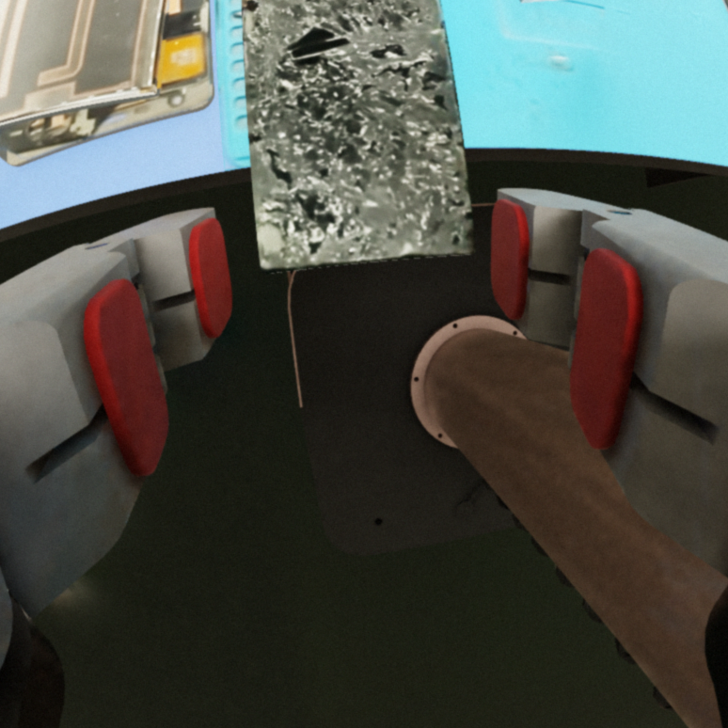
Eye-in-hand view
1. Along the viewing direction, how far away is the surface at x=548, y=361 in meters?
0.381
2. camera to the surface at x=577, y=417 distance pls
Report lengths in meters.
0.078
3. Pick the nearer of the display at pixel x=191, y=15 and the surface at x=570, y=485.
display at pixel x=191, y=15
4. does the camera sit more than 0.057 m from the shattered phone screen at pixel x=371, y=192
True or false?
true
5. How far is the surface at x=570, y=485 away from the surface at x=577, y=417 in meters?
0.204
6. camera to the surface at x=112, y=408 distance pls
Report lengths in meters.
0.062
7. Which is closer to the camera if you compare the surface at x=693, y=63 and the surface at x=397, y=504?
surface at x=693, y=63
